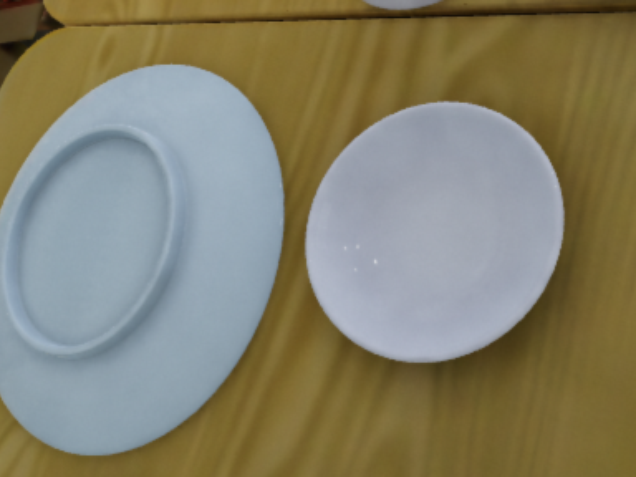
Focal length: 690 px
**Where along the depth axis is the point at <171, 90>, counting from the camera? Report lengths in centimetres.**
Roughly 35.4 cm.

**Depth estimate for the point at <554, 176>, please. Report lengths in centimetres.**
Roughly 22.3 cm.

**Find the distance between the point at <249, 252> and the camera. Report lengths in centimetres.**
Roughly 30.4 cm.

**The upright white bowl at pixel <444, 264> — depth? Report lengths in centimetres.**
Roughly 25.6 cm.

